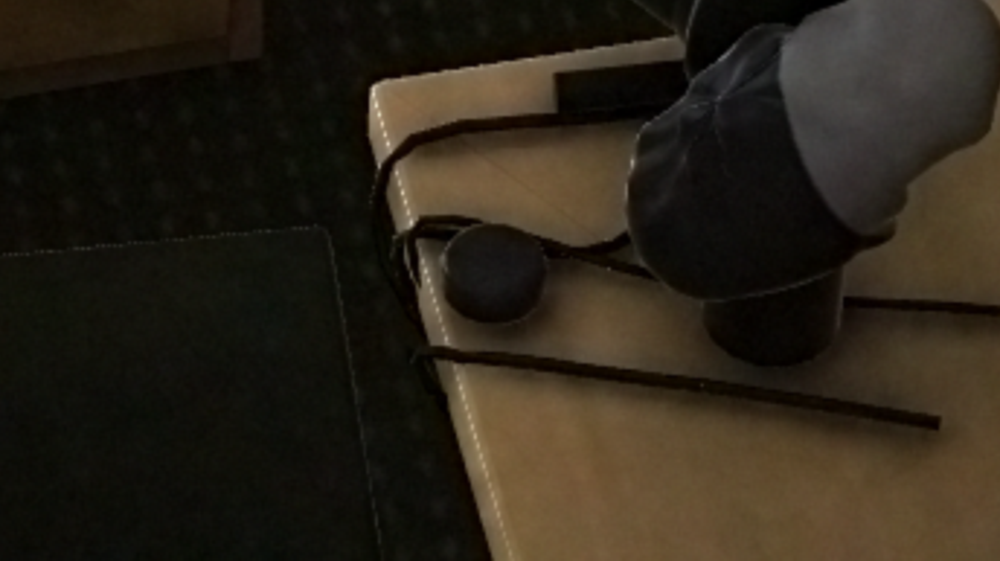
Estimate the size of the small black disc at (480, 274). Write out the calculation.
Actual size ≈ 3.3 cm
Edge pixels: (442, 274), (546, 274)
Apparent size = 546 - 442 = 104 px
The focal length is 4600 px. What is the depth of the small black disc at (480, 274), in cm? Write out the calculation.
Depth = focal length × actual size / apparent size = 4600 × 3.3 / 104 = 146.0 cm
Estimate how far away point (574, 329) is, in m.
1.445
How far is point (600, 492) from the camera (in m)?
1.397
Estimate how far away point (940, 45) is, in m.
1.345
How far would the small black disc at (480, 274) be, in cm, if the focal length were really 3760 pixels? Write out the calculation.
Depth = focal length × actual size / apparent size = 3760 × 3.3 / 104 = 119.3 cm
